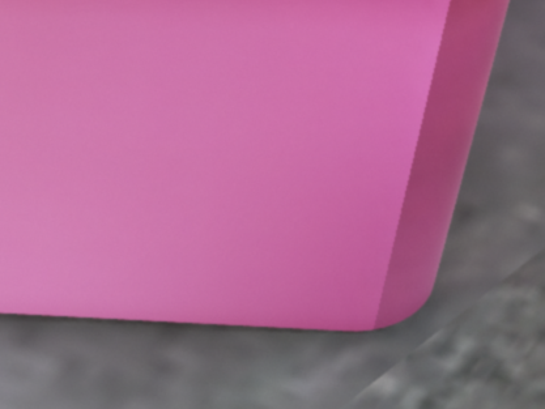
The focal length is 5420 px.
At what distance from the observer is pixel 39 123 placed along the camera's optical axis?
3.417ft

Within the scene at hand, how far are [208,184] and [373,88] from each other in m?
0.042

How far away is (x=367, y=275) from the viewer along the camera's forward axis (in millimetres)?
1072

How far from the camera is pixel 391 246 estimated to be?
1067 millimetres

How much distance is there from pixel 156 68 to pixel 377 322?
0.084m

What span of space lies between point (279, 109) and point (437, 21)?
3.8 centimetres

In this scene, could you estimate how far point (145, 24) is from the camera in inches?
40.22

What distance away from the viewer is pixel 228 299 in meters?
1.078

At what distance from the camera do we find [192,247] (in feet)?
3.499

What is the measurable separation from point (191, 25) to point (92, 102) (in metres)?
0.029

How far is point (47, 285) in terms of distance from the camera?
1075mm

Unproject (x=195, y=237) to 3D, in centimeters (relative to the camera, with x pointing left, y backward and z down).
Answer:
(1.5, -106.4, 0.6)

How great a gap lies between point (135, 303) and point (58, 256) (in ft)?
0.066

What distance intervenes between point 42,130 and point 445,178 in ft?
0.263

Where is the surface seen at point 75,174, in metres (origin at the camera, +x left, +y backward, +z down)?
(0.038, -1.052, -0.006)

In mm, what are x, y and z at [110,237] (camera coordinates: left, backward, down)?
(32, -1065, 6)

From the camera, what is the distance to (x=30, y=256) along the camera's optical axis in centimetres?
106.9

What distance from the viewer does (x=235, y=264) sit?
107.0cm
